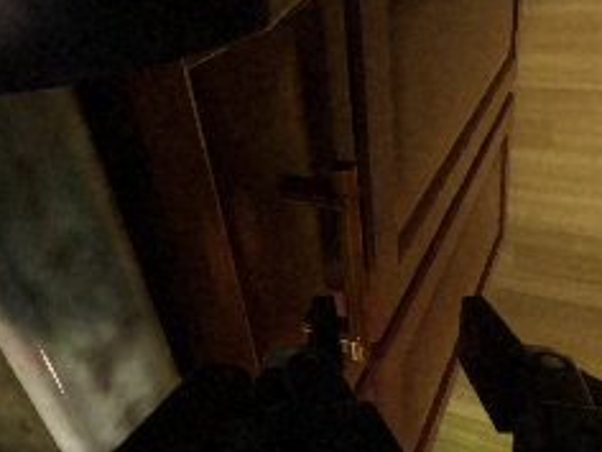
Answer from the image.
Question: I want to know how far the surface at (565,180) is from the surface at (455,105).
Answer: The vector from the surface at (565,180) to the surface at (455,105) has a length of 59.1 cm.

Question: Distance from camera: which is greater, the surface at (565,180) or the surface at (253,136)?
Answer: Seen from the camera, of the surface at (565,180) and the surface at (253,136) the further one is the surface at (565,180).

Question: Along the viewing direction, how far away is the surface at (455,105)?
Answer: Looking through the camera, the surface at (455,105) is about 49.0 cm away.

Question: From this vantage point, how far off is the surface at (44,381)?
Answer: The estimated depth of the surface at (44,381) from the camera is 12.5 cm.

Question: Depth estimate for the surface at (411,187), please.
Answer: From where the picture was taken, the surface at (411,187) is about 40.9 cm away.

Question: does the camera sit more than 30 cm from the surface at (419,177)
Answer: Yes.

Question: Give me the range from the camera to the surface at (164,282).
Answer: The distance between the lens and the surface at (164,282) is 18.6 cm.

